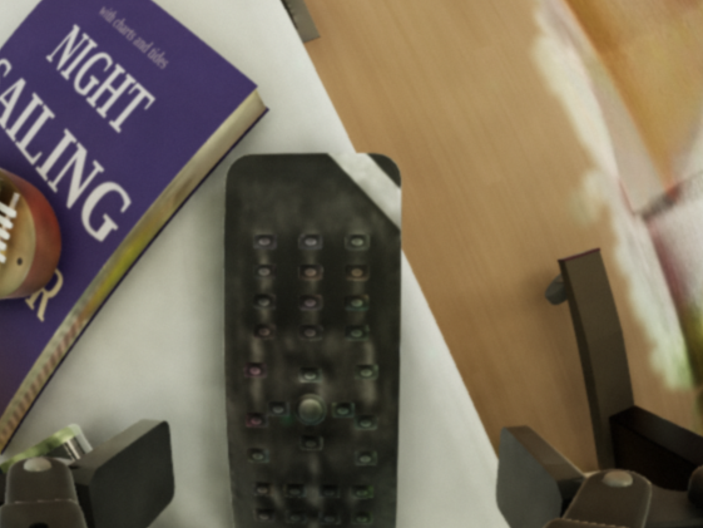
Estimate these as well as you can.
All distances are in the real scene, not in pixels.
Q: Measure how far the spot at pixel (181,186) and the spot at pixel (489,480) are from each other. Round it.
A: 16 cm
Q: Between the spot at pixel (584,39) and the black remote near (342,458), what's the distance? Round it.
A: 95 cm
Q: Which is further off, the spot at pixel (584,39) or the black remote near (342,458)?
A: The spot at pixel (584,39)
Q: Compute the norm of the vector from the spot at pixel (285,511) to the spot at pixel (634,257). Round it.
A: 86 cm
